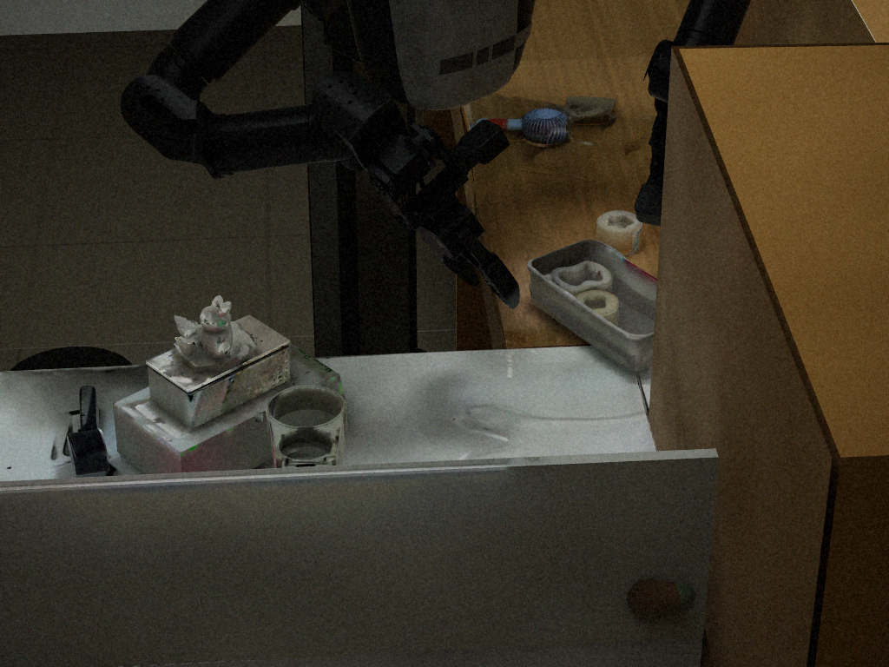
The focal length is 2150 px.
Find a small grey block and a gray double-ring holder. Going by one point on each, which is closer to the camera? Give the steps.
Small grey block: at (598, 115), depth ≈ 352.3 cm
Gray double-ring holder: at (285, 455), depth ≈ 241.9 cm
Depths: 241.9 < 352.3
Answer: gray double-ring holder
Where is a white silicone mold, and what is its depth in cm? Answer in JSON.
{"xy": [577, 270], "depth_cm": 306.1}
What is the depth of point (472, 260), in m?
2.730
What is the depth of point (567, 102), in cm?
356.4
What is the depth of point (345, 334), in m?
3.401
